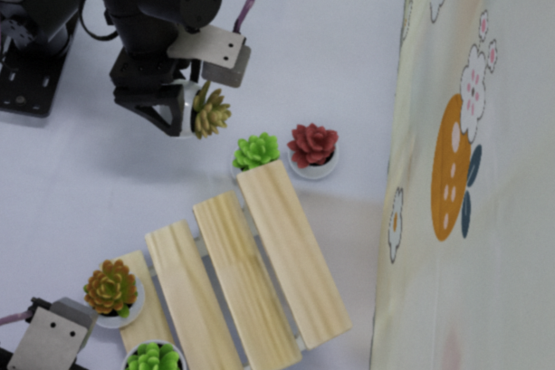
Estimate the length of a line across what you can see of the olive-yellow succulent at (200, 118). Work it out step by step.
Real span ≈ 5.8 cm
Edges: (200, 85), (201, 138)
Span in pixels = √((201 - 200)² + (138 - 85)²) = 53 px
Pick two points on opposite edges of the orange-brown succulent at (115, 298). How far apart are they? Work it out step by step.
Real span ≈ 6.6 cm
Edges: (93, 274), (134, 318)
Span in pixels = √((134 - 93)² + (318 - 274)²) = 60 px
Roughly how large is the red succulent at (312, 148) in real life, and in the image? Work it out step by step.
Real span ≈ 7.0 cm
Edges: (312, 123), (312, 178)
Span in pixels = 178 - 123 = 55 px
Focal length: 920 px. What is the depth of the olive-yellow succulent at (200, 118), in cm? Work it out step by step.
Distance from the camera = focal length × real span / span in pixels = 920 × 5.8 / 53 = 100.7 cm
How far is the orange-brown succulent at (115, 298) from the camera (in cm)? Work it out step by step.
Distance from the camera = focal length × real span / span in pixels = 920 × 6.6 / 60 = 101.2 cm
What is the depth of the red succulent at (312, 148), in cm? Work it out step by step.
Distance from the camera = focal length × real span / span in pixels = 920 × 7.0 / 55 = 117.1 cm
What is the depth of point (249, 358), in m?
0.934
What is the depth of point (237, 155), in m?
1.118
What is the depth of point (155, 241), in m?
1.015
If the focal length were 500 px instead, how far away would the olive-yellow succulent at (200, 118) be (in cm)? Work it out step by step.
Distance from the camera = focal length × real span / span in pixels = 500 × 5.8 / 53 = 54.7 cm
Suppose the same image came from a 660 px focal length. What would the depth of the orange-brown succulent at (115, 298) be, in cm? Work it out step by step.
Distance from the camera = focal length × real span / span in pixels = 660 × 6.6 / 60 = 72.6 cm
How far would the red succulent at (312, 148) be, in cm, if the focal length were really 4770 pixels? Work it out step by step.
Distance from the camera = focal length × real span / span in pixels = 4770 × 7.0 / 55 = 607.1 cm
